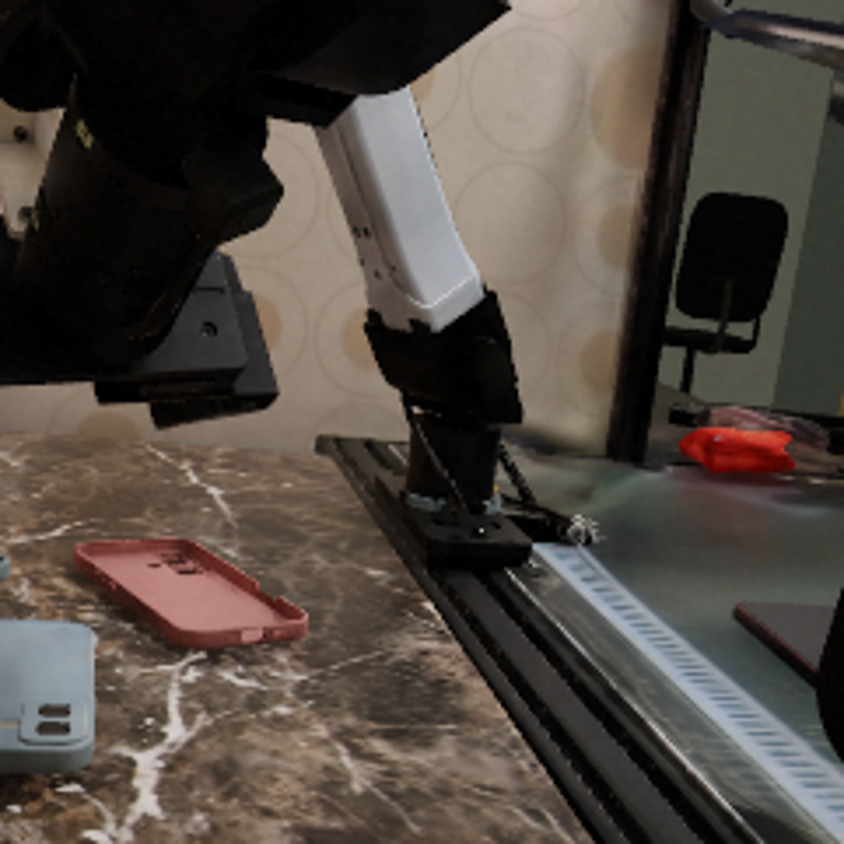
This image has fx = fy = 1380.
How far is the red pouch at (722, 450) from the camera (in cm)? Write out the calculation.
Real size ~ 9.5 cm
Opposite edges: (680, 450), (784, 450)
Size in pixels = 784 - 680 = 104 px
Distance = focal length * real size / size in pixels = 1380 * 9.5 / 104 = 126.1 cm
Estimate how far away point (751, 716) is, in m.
0.651
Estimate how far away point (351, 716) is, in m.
0.607
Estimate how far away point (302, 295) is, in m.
1.208
